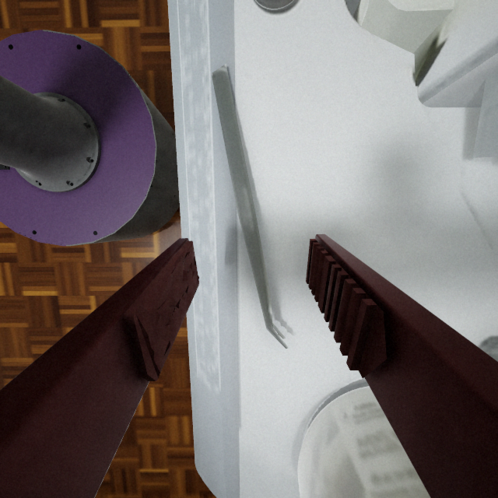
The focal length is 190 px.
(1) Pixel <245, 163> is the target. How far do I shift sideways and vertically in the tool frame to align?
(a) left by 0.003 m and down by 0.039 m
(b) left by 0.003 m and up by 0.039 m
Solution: b
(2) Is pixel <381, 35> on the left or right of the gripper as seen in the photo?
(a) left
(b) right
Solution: b
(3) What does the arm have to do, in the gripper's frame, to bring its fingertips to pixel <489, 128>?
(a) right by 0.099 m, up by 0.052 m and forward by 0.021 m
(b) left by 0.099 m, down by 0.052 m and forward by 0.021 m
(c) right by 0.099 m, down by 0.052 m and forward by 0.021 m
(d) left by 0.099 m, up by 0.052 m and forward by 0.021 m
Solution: a
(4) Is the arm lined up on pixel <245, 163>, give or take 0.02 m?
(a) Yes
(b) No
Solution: b
